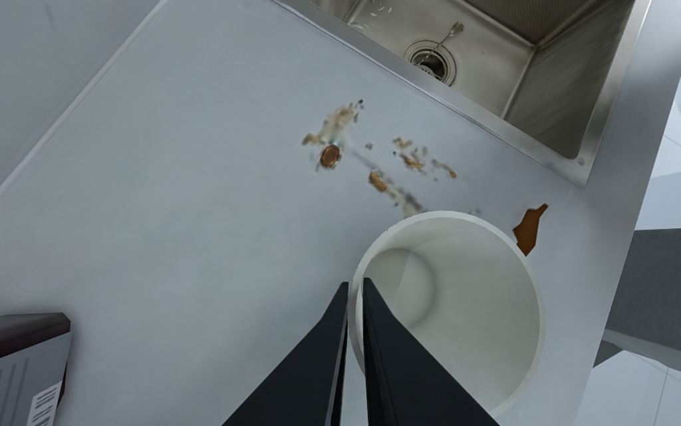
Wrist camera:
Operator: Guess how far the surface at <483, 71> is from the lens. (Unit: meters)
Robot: 0.481 meters.
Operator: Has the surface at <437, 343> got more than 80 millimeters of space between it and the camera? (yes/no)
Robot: Yes.
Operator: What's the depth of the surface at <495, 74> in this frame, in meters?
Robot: 0.484 meters.
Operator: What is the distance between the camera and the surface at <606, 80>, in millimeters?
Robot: 301 millimeters.
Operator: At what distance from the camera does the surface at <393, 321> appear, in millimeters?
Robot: 72 millimeters.
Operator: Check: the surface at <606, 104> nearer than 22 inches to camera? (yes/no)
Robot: Yes.
